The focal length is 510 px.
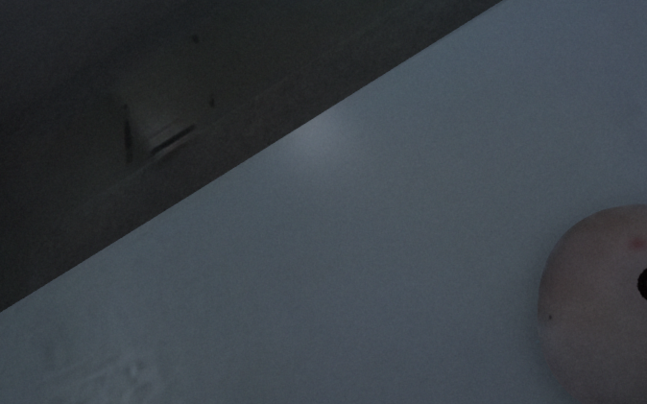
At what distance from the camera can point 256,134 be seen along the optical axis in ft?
4.868

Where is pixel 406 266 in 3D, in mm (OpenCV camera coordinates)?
(50, 38, 308)

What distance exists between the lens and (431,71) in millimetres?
359

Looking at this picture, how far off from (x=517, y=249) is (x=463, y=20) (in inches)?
46.85

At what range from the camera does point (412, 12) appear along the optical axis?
141.4 centimetres

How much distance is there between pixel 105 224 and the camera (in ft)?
5.275

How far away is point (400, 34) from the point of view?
4.592ft

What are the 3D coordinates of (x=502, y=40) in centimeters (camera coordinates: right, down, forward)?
(12.6, -11.3, 34.3)

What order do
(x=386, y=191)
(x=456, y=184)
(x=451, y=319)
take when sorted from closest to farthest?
1. (x=451, y=319)
2. (x=456, y=184)
3. (x=386, y=191)

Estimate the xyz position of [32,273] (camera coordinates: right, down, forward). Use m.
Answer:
(-0.870, 0.210, 1.657)

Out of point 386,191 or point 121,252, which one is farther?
point 121,252

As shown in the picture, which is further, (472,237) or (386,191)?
(386,191)

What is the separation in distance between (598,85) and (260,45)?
4.815 feet

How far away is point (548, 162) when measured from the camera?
0.960ft

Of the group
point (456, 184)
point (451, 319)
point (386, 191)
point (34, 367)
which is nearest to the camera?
point (451, 319)

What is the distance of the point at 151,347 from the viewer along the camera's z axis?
0.369 metres

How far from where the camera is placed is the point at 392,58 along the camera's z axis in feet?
4.517

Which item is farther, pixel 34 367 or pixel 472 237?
pixel 34 367

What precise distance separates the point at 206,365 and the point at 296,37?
139.1 cm

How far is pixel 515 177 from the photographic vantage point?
0.298 metres

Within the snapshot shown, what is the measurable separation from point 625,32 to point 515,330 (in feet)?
0.659

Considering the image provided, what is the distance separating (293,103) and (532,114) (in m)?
1.205

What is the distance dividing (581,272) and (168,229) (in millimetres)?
304
